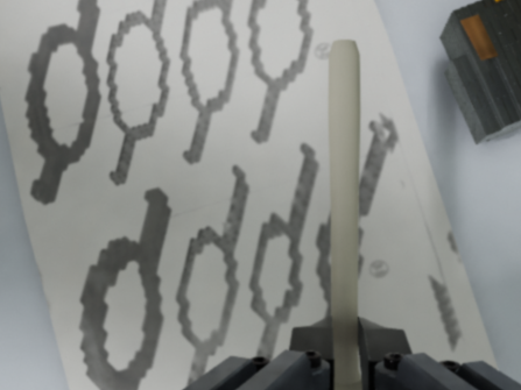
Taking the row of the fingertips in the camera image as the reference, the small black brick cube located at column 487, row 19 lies above it.
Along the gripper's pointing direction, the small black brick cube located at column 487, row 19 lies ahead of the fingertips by 2.3 in.
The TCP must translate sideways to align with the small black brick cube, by 2.4 in right.
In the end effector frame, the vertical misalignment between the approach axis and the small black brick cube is 4.5 in up.
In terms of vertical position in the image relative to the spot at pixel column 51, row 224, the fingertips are further down.
